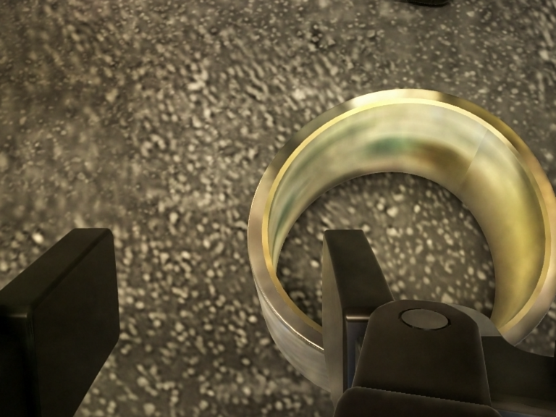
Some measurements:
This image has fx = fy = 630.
Seen from the camera, pixel 40,289 lies at a depth of 8.0 cm.
Pixel 473,7 is at a depth of 25.7 cm.
The z-distance from the camera to pixel 517,8 is 25.7 cm.
The distance between the lens and pixel 297,208 is 21.1 cm.
The range from the camera to pixel 69,195 is 22.6 cm.
From the viewpoint of this photo, pixel 428,257 is 21.5 cm away.
Between pixel 17,202 and pixel 473,7, the distance is 19.4 cm.
From where the picture was taken, pixel 17,202 is about 22.5 cm away.
